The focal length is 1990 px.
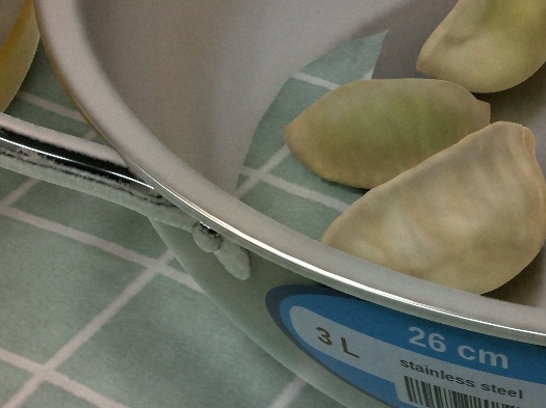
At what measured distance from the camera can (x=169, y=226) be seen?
1.259 feet

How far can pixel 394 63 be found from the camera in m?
0.50

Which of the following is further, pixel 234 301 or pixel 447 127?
pixel 447 127

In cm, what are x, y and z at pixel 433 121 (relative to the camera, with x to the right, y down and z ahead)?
(3.7, -1.9, 46.0)

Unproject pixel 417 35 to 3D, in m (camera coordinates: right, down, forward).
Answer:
(0.037, -0.044, 0.513)

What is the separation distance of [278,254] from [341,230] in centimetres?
9.2

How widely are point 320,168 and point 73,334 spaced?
0.244 feet

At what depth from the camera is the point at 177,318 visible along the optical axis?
432 mm

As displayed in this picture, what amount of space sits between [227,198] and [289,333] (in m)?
0.03

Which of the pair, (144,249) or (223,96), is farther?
(223,96)

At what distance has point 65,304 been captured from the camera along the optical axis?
43.8 cm

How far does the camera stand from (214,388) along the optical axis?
0.41m

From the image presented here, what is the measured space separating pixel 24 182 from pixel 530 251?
0.410 ft

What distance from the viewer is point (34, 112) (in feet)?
1.64

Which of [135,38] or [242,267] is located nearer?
[242,267]

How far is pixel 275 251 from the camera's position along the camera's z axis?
336 millimetres

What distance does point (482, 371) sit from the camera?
1.107ft
